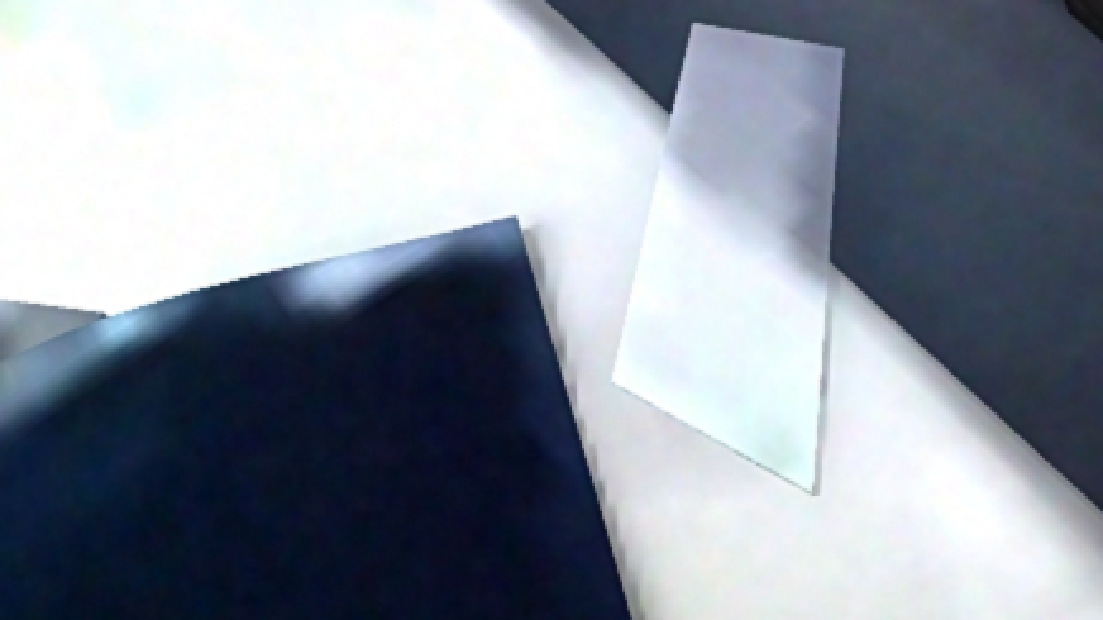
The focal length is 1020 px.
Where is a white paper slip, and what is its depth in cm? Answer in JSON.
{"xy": [767, 254], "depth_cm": 13.9}
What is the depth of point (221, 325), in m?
0.140
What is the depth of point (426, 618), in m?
0.119
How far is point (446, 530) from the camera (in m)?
0.125
